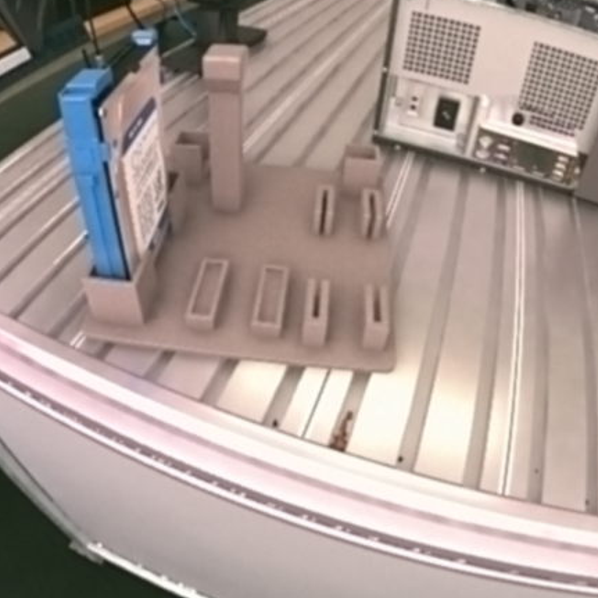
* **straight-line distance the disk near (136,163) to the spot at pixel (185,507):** 0.275 metres
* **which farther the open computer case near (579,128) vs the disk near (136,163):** The open computer case
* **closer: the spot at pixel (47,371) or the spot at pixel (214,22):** The spot at pixel (47,371)
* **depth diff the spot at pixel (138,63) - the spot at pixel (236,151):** -0.101 metres
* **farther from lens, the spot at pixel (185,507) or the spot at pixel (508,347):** The spot at pixel (185,507)
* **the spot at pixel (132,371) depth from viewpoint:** 0.306 metres
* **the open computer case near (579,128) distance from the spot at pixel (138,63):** 0.405 metres
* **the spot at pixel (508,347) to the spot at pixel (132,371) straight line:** 0.253 metres
